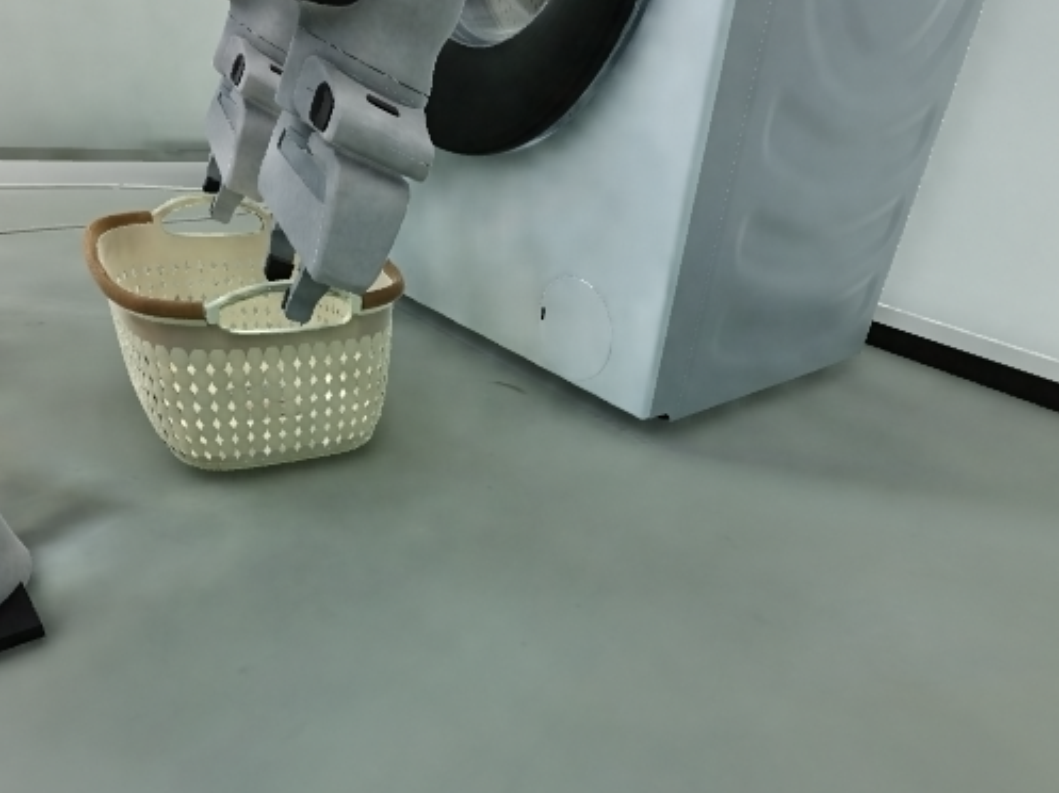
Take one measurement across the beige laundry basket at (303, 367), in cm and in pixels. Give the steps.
Real size ≈ 21.6 cm
Opposite edges: (121, 347), (393, 302)
Size in the image = √((393 - 121)² + (347 - 302)²) = 276 px
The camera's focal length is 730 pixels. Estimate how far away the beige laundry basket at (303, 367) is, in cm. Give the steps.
Depth = focal length × real size / size in the image = 730 × 21.6 / 276 = 57.1 cm
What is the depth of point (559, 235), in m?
0.742
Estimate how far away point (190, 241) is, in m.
0.738
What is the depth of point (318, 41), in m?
0.434
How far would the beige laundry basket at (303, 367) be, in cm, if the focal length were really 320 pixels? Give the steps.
Depth = focal length × real size / size in the image = 320 × 21.6 / 276 = 25.0 cm
